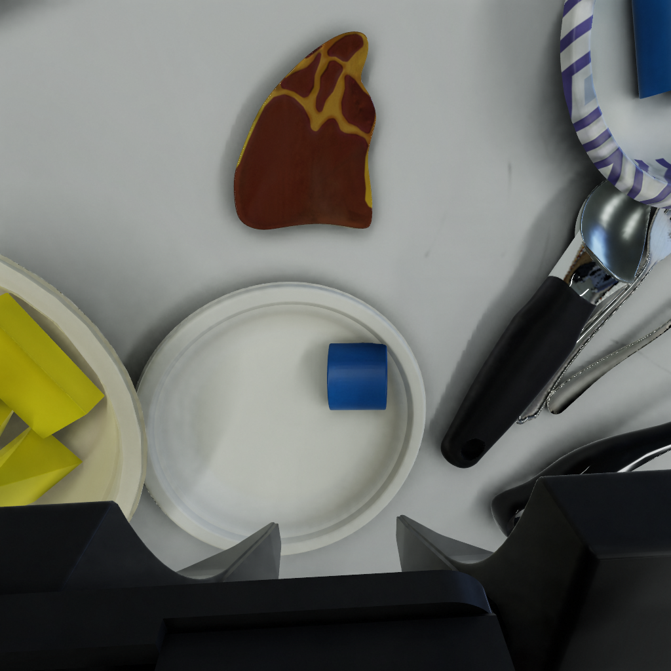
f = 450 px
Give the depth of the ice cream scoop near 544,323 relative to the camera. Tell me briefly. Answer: Roughly 23.0 cm from the viewpoint.
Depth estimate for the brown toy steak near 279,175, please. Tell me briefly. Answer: The camera is 19.9 cm from the brown toy steak near 279,175.
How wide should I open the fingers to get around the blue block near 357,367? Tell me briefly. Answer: I'd put it at 2.9 cm.
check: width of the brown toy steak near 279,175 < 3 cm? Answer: no
